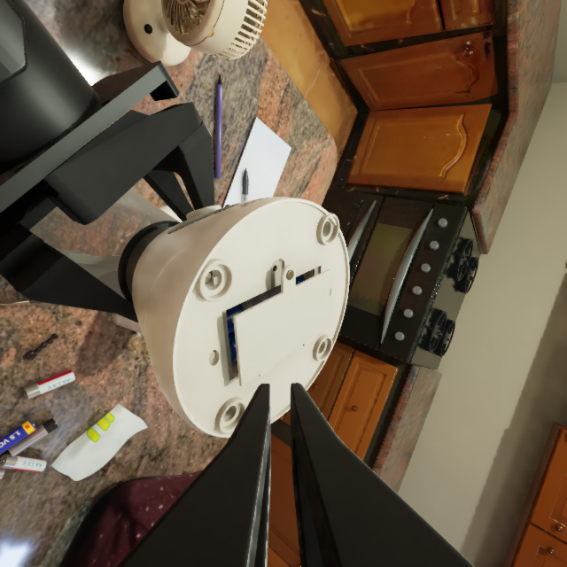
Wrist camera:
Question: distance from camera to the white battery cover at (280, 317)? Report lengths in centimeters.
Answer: 14.1 cm

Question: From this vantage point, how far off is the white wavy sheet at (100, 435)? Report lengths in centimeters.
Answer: 47.9 cm

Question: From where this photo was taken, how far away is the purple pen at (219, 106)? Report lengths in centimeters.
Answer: 47.8 cm

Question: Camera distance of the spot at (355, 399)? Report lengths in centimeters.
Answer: 178.0 cm

